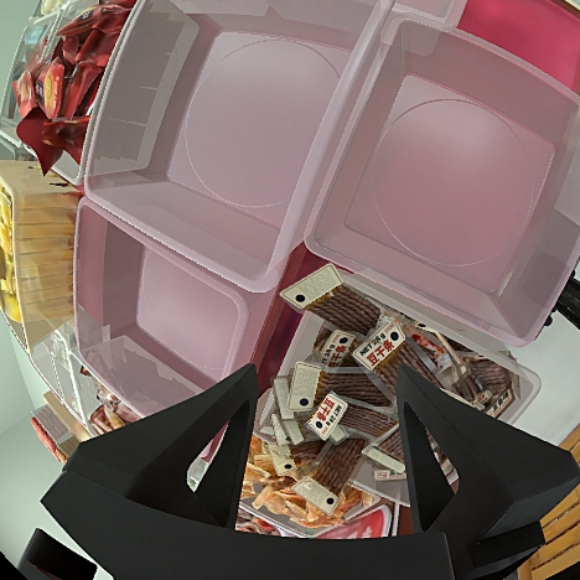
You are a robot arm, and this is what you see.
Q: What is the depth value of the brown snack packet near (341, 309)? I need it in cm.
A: 33.0cm
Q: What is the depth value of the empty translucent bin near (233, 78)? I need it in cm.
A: 33.4cm
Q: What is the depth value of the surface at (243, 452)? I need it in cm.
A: 9.4cm
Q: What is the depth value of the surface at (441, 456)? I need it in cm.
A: 34.6cm
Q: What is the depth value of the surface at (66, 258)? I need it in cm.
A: 40.9cm
